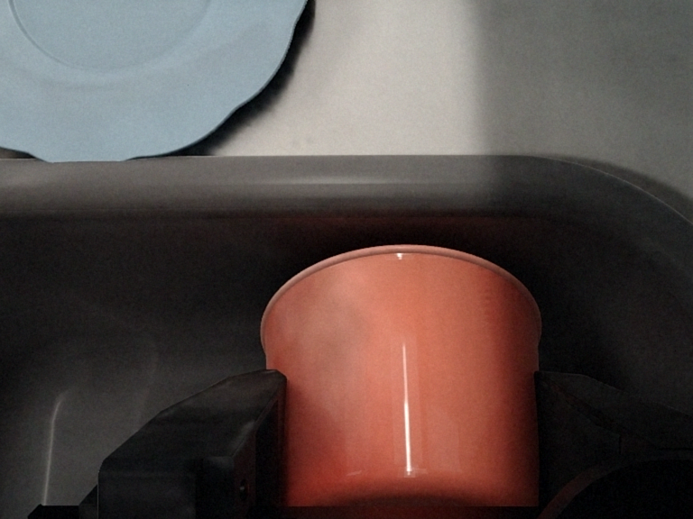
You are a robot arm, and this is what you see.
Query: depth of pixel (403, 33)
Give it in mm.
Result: I'd say 133 mm.
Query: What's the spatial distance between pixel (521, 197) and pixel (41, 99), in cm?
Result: That's roughly 9.0 cm.
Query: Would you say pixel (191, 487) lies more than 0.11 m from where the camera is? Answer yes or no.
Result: No.
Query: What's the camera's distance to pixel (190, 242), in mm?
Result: Around 128 mm.
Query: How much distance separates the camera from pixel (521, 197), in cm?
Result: Around 11.7 cm.
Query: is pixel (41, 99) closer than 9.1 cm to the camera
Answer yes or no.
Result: No.
